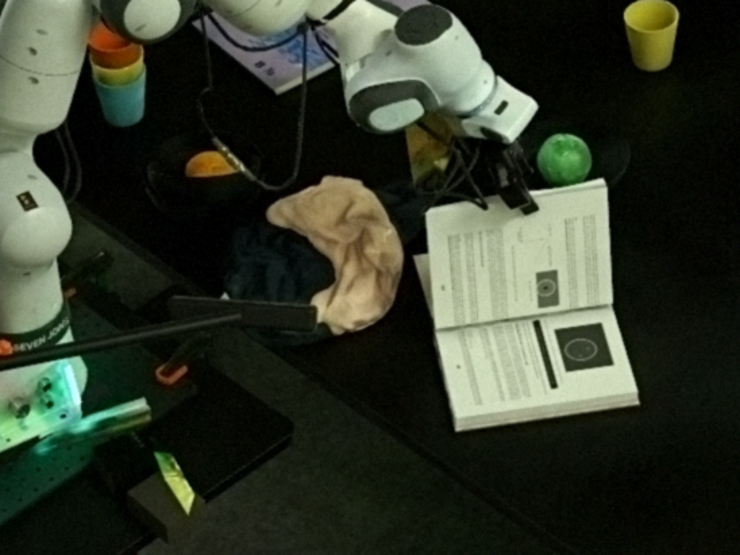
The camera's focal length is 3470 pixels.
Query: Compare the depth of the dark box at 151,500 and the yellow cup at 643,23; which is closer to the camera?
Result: dark box
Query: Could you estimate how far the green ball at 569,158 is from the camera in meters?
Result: 4.75
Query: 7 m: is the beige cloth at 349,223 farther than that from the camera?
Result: No.
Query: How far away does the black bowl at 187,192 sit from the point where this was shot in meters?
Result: 4.70
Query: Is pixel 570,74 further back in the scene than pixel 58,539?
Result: Yes.
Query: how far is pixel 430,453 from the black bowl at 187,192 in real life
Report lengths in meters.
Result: 0.54
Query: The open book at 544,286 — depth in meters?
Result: 4.54
